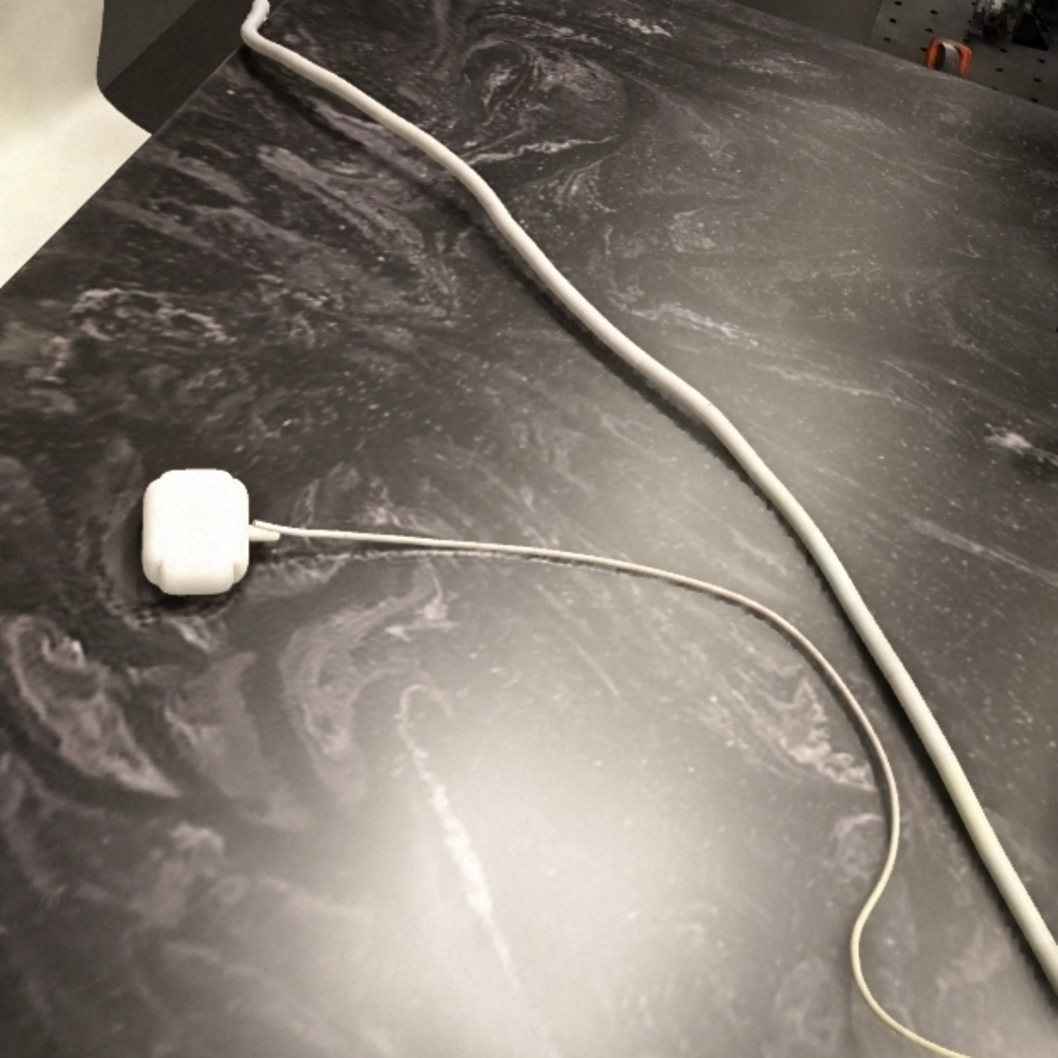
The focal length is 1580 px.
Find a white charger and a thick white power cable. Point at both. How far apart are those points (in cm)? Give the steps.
White charger: pixel (203, 513), depth ≈ 64.5 cm
Thick white power cable: pixel (777, 494), depth ≈ 69.8 cm
Gap in the image plane ≈ 24.8 cm
Depth gap = 69.8 - 64.5 = 5.3 cm
Straight-line distance = sqrt(gap in the image plane^2 + depth gap^2) = sqrt(24.8^2 + 5.3^2) = 25.4 cm
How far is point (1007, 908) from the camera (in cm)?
58.9
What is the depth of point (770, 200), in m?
0.84
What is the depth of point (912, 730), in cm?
63.5
